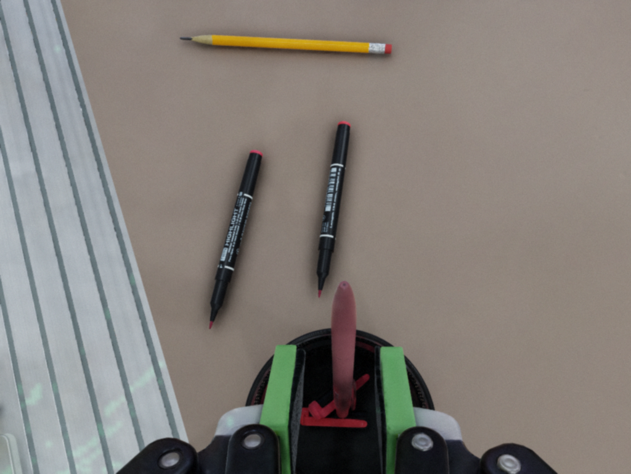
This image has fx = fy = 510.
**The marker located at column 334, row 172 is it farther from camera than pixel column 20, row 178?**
No

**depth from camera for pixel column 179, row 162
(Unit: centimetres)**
36.3 centimetres

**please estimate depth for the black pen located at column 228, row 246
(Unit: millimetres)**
331 millimetres

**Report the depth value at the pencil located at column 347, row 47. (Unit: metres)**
0.376 metres

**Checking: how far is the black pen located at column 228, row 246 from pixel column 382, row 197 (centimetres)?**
10.9 centimetres

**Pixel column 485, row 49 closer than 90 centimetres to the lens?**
Yes

